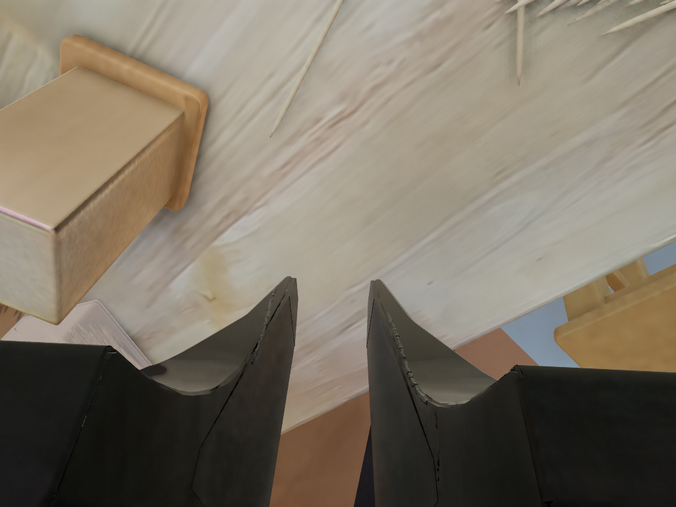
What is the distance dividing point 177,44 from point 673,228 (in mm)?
188

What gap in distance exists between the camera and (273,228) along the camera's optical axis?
0.236 meters

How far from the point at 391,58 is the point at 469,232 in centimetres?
7.4

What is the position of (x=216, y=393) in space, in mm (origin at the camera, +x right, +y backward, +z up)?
(-15, -70, -18)

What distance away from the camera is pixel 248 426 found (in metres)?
0.093

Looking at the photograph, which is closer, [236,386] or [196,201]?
[236,386]

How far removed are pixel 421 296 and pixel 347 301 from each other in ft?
0.113

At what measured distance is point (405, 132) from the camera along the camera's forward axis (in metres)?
0.197

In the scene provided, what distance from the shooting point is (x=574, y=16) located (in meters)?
0.163

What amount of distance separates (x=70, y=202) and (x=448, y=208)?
13.1 cm

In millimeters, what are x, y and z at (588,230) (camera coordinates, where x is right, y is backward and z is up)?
(93, -204, 8)

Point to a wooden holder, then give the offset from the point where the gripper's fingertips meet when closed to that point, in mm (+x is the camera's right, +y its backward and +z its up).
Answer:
(71, 55), offset (-95, -51, 77)

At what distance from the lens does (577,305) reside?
660 mm

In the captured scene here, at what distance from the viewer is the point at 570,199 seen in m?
0.198

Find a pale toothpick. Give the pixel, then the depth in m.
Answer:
(319, 40), 0.181 m

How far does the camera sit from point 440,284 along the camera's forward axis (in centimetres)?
23.4

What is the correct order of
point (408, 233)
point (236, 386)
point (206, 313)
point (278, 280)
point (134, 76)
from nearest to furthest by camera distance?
point (236, 386) < point (134, 76) < point (408, 233) < point (278, 280) < point (206, 313)

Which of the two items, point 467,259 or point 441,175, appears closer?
point 441,175

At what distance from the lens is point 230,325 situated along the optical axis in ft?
0.348
